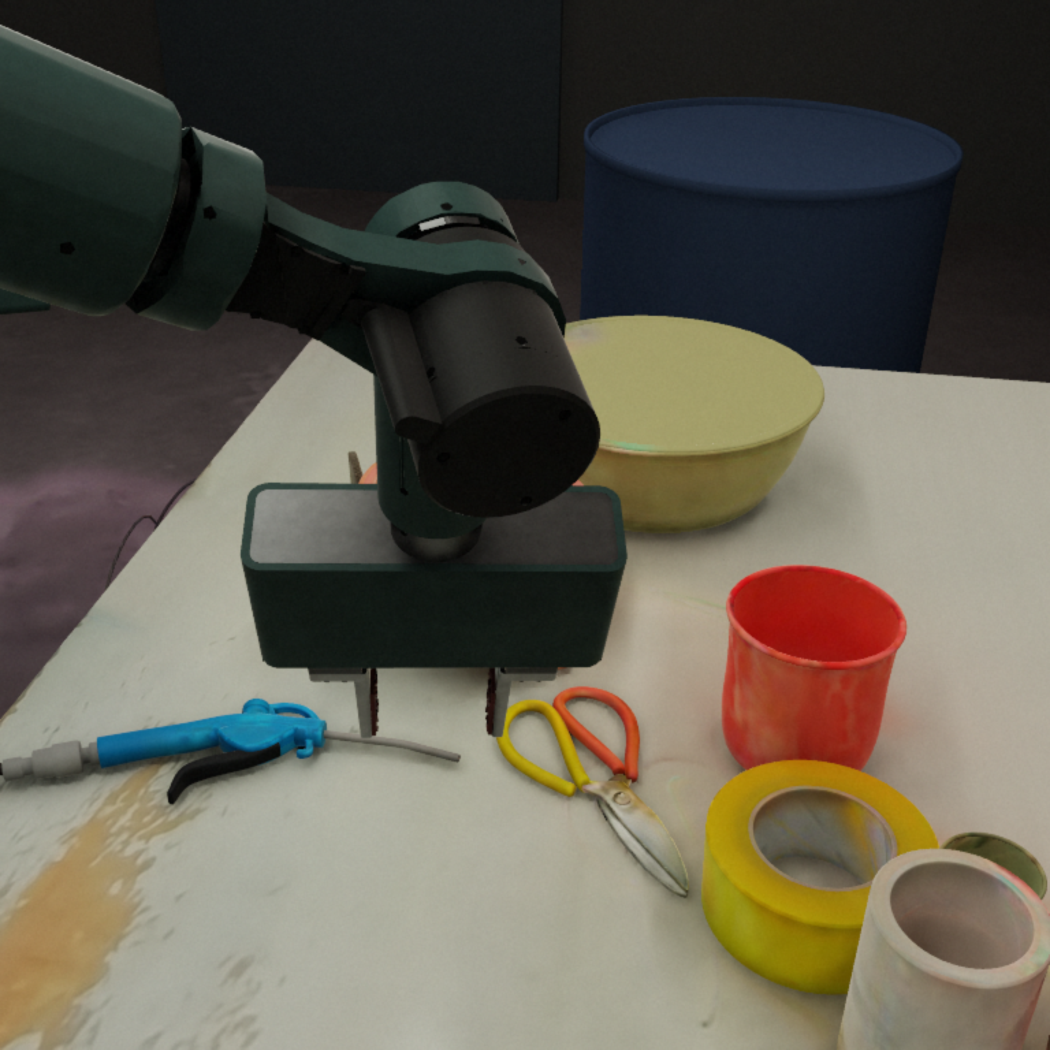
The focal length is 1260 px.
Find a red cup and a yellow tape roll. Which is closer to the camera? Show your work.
Red cup: pixel (829, 699), depth: about 80.2 cm
Yellow tape roll: pixel (769, 912), depth: about 69.2 cm
Depths: 69.2 < 80.2
Answer: yellow tape roll
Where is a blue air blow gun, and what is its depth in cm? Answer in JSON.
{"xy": [259, 734], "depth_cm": 86.8}
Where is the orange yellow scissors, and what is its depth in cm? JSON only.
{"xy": [624, 803], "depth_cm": 82.9}
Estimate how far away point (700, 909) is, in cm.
76.2
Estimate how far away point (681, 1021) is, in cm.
69.3
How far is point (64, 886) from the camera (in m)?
0.773
